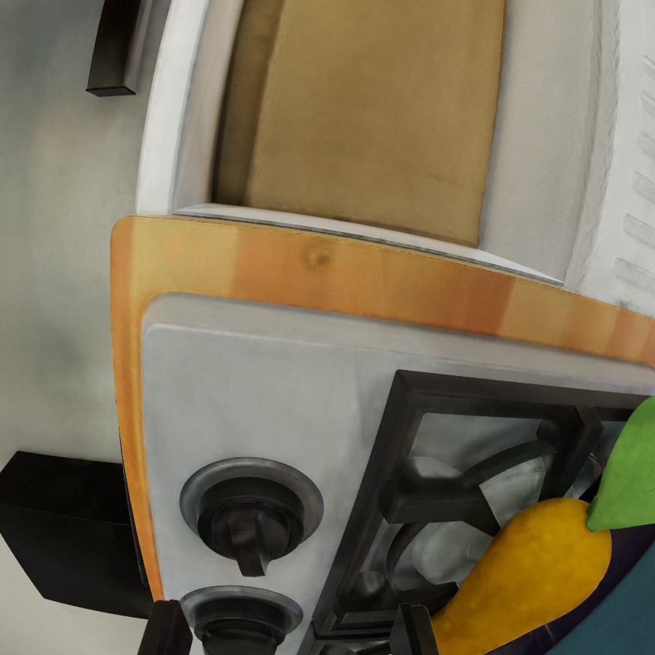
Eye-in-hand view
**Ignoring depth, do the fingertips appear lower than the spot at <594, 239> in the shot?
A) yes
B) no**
A) yes

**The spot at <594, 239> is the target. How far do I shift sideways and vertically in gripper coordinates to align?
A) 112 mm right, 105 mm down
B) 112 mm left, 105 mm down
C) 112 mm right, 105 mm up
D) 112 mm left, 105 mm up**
C) 112 mm right, 105 mm up

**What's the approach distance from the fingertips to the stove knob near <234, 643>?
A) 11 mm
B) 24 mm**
B) 24 mm

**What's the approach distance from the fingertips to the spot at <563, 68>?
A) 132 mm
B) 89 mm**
B) 89 mm

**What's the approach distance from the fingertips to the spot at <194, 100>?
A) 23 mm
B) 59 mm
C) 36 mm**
B) 59 mm

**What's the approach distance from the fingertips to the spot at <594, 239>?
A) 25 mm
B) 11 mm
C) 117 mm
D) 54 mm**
D) 54 mm

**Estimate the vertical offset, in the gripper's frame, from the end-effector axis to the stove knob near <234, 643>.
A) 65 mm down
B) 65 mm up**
A) 65 mm down

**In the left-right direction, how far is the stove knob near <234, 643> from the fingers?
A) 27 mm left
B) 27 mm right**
A) 27 mm left

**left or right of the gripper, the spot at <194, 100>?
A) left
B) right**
A) left

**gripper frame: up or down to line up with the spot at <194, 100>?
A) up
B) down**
A) up

